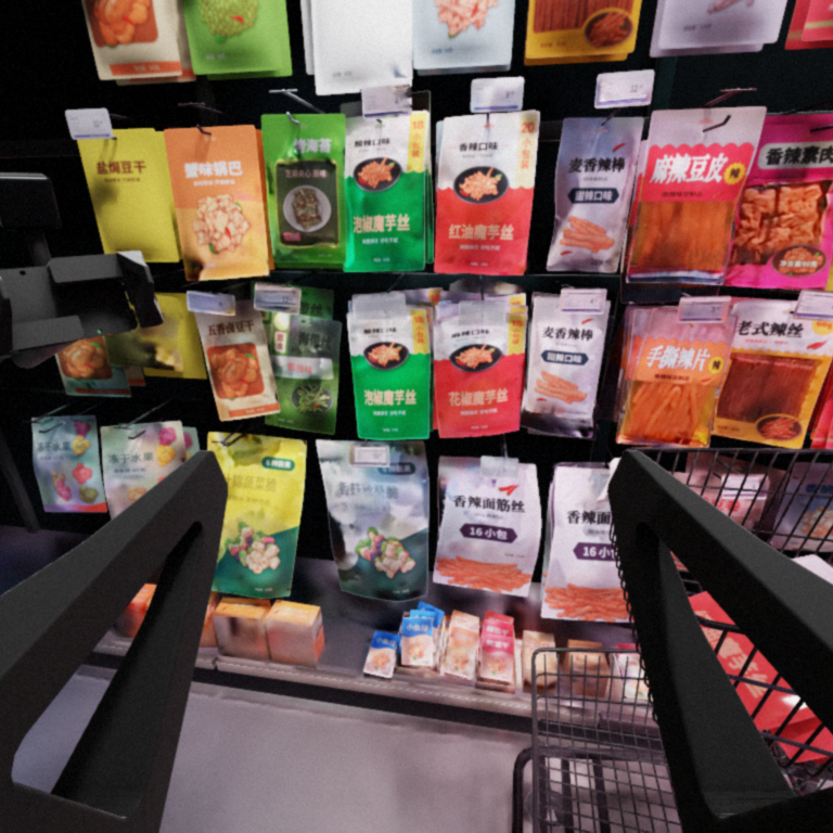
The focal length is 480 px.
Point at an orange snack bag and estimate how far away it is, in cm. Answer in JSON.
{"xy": [205, 212], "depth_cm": 88.9}
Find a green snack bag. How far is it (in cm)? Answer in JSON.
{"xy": [394, 392], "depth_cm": 99.4}
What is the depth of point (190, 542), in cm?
9.8
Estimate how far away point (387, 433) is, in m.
1.026
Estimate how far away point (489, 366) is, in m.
0.966
